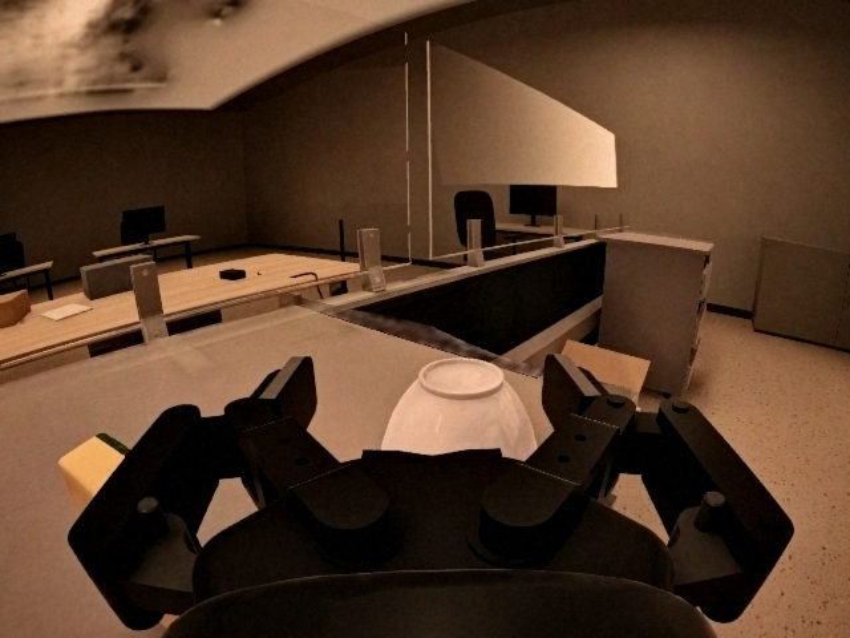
Getting the TCP in line with point 437,422 takes 7 mm to the right and 82 mm down.
The planar move that aligns the end effector with point 492,412 is 45 mm to the right and 77 mm down.
In the plane normal to the approach direction, the tool must move to align with point 460,379 by 25 mm to the right and 67 mm down.
